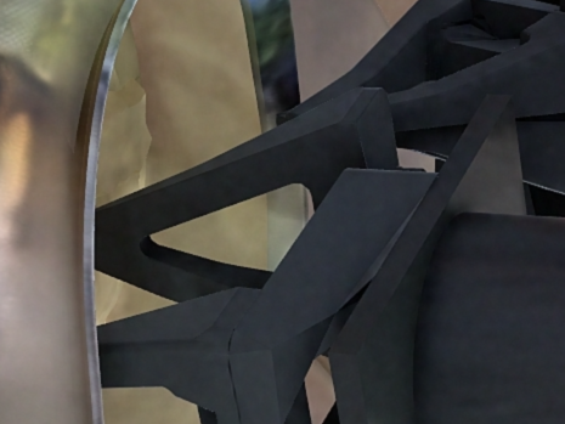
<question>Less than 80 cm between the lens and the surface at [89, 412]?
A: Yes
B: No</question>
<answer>A</answer>
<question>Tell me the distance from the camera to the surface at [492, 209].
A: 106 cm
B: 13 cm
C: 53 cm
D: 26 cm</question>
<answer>C</answer>
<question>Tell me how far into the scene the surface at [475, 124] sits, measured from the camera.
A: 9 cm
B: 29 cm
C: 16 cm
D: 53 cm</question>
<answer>D</answer>
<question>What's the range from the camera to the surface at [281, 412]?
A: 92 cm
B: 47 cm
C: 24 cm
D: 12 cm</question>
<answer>B</answer>
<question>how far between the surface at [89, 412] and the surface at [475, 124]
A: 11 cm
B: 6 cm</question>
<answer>A</answer>
